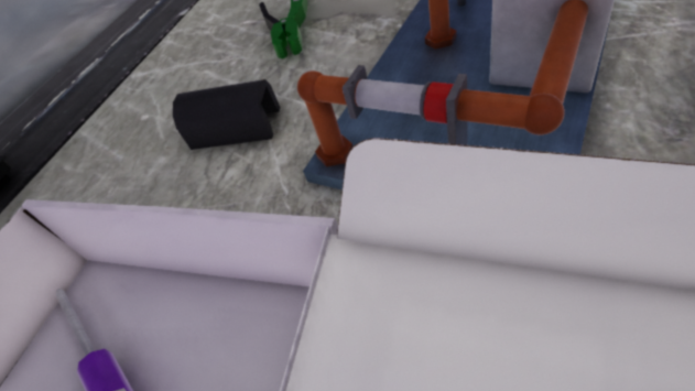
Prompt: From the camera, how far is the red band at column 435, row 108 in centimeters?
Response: Approximately 22 cm

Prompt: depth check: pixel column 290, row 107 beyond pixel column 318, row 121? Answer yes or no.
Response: Yes

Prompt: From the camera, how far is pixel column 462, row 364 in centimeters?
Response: Approximately 16 cm

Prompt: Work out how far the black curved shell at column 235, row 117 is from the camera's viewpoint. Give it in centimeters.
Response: Approximately 34 cm

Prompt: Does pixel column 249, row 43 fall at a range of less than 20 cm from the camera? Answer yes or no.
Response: No

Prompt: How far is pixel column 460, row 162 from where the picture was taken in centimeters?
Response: Approximately 16 cm

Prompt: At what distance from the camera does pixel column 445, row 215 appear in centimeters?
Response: Approximately 17 cm

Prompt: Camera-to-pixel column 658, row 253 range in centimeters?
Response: Approximately 16 cm

